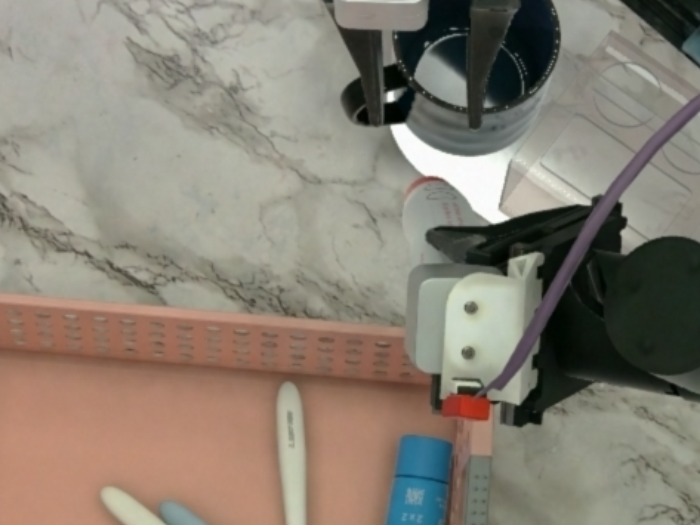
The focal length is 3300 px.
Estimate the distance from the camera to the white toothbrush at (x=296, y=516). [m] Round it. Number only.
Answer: 1.8
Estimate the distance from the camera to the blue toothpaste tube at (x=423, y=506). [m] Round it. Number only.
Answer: 1.7
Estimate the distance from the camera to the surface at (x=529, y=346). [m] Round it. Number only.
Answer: 1.3
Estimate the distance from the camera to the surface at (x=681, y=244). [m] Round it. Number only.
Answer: 1.3
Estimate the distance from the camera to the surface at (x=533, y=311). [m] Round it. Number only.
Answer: 1.4
